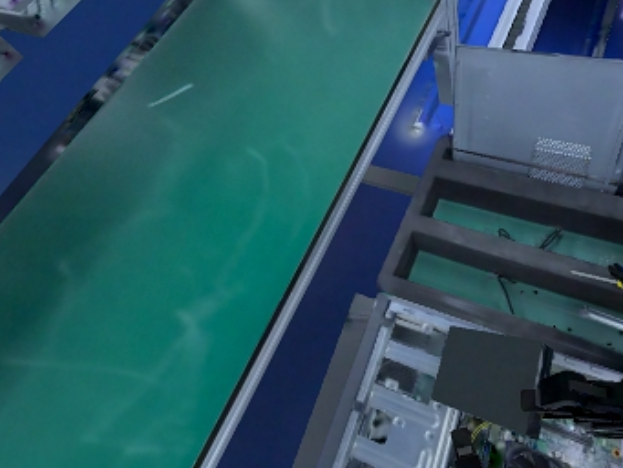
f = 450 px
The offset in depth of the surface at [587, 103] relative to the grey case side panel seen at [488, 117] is -13 centimetres.
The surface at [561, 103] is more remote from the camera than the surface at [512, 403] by 25 centimetres.
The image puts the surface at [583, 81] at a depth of 73 centimetres.
